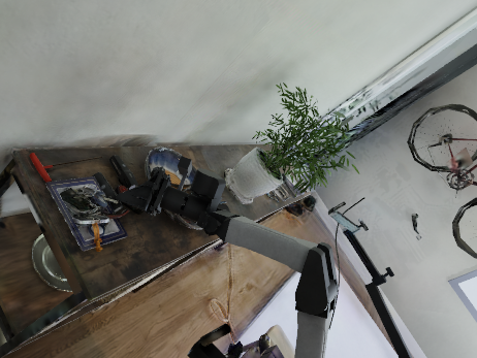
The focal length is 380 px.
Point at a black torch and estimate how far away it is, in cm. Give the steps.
Position in the image: (110, 194)
Opposite edges: (97, 173), (119, 209)
Span in the image = √((119 - 97)² + (209 - 173)²) = 42 px
Physical span ≈ 10.4 cm
Distance = focal length · physical span / span in the image = 380 · 10.4 / 42 = 94.1 cm
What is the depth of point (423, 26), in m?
1.76
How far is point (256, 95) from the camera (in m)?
1.37
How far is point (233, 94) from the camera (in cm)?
124.3
